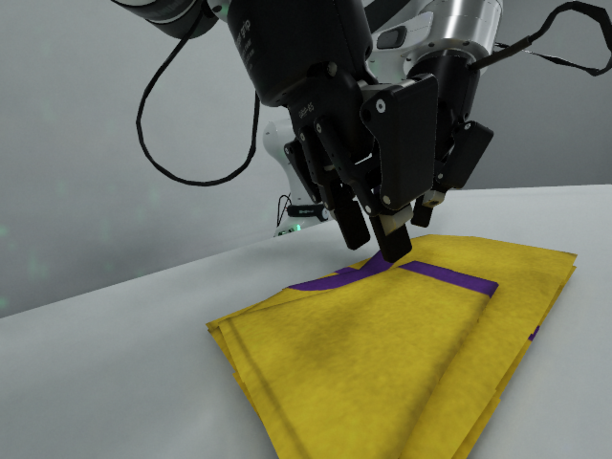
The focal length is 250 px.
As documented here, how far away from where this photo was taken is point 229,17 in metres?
0.132

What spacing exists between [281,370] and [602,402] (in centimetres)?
13.3

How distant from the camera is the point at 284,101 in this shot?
16.6 cm

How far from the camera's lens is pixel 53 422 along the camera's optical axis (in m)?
0.114

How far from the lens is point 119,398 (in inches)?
4.91

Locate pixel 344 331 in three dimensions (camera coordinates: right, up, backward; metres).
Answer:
(0.021, -0.055, -0.133)

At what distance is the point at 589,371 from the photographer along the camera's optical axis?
0.116 meters

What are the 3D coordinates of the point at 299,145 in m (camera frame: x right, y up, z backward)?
(-0.005, 0.069, -0.204)

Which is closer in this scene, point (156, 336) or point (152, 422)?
point (152, 422)

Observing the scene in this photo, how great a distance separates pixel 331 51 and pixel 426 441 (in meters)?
0.162

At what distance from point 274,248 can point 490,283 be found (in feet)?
0.937

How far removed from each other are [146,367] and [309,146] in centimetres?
16.9

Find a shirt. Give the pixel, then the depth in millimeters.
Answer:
(368,335), 128 millimeters

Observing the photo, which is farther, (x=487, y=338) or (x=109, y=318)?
(x=109, y=318)

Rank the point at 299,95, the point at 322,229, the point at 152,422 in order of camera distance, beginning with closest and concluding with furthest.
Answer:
1. the point at 152,422
2. the point at 299,95
3. the point at 322,229

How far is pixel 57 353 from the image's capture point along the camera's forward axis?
167mm

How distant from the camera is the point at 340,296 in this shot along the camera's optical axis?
6.80 inches

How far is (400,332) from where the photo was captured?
0.129m
